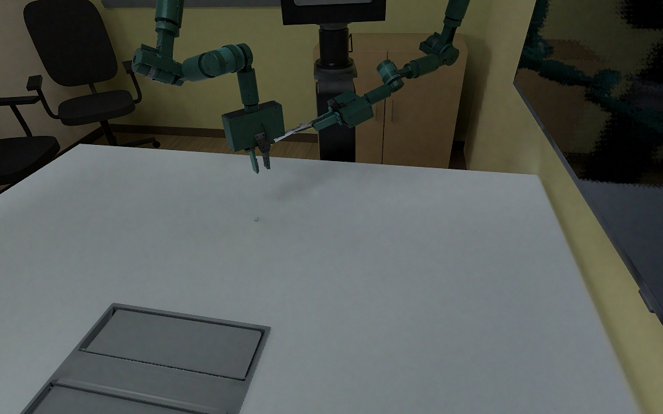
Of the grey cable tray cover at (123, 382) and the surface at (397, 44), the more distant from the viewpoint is the surface at (397, 44).
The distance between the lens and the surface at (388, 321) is 83.4 cm.
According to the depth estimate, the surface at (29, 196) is 129.0 cm from the camera.
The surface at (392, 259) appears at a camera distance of 98.9 cm.
